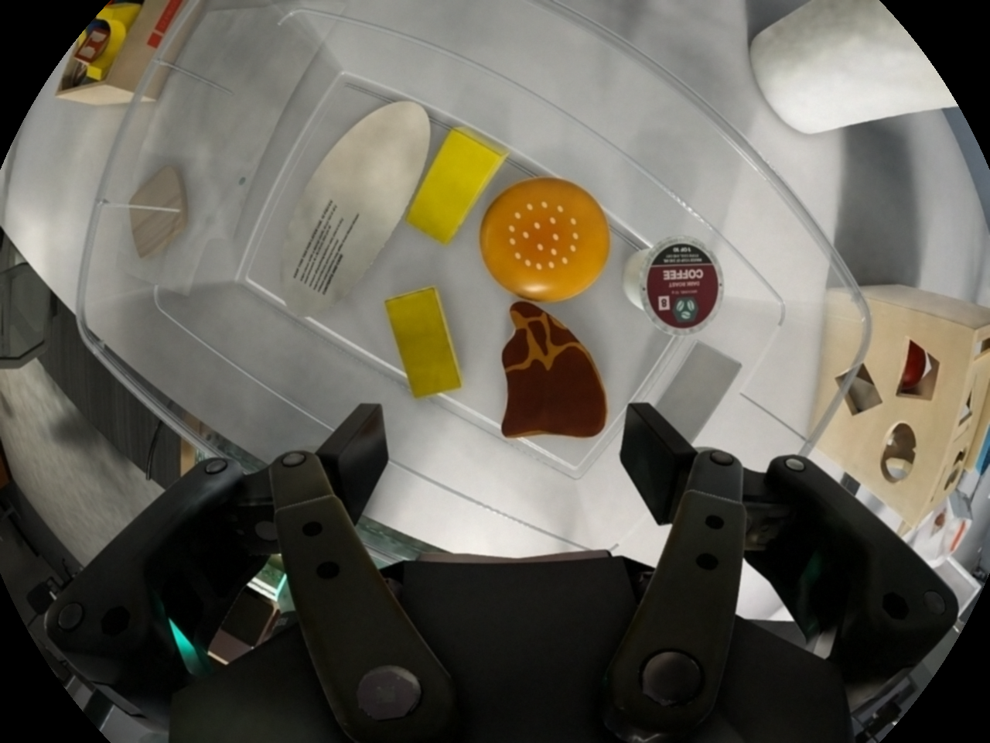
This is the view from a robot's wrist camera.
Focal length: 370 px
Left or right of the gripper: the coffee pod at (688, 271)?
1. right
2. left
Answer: 1.
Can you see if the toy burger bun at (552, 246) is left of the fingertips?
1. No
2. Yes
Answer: 1.
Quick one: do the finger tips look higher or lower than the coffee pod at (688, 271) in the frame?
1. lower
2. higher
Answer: 1.
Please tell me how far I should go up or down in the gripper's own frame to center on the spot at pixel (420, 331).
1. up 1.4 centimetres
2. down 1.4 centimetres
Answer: 1.
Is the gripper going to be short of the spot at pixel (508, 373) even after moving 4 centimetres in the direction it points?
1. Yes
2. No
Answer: 1.
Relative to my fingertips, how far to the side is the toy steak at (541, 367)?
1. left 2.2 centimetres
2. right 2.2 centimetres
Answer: 2.
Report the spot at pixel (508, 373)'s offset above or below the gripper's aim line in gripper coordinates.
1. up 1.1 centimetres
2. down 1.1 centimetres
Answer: 2.
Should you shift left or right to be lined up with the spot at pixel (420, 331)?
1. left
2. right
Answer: 1.
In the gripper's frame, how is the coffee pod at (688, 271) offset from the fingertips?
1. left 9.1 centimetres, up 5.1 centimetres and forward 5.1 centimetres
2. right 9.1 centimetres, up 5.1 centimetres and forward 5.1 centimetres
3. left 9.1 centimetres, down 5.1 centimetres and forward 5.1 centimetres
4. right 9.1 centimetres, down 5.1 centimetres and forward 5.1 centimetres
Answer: 2.
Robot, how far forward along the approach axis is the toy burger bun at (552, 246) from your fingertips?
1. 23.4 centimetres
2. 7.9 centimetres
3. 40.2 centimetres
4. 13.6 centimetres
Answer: 2.
